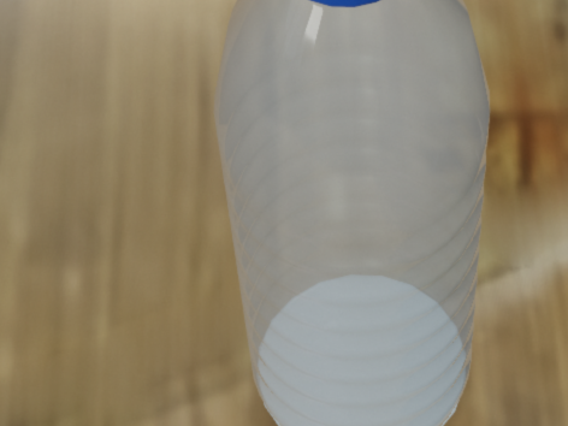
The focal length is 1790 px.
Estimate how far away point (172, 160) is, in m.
0.555
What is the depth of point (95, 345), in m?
0.520
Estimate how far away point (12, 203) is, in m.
0.548
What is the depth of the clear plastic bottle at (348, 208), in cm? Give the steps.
Physical size ≈ 5.9 cm
Edges: (228, 213), (482, 204)
Apparent size = √((482 - 228)² + (213 - 204)²) = 254 px
Distance from the camera = focal length · physical size / apparent size = 1790 · 5.9 / 254 = 41.6 cm
